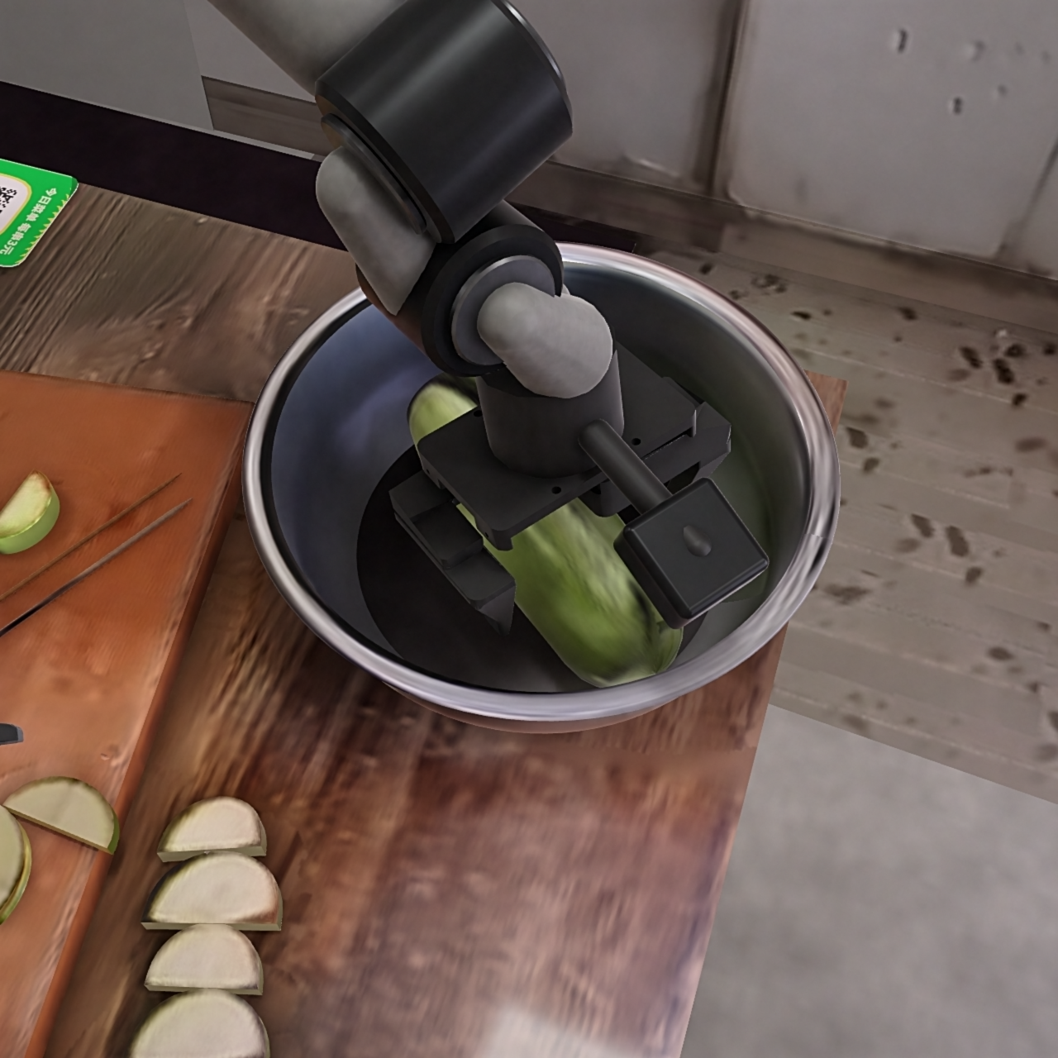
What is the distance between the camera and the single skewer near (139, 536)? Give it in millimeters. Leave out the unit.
610
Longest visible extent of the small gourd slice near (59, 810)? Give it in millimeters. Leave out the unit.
46
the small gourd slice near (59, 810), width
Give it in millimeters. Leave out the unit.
23
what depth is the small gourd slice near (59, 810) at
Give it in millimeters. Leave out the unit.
527
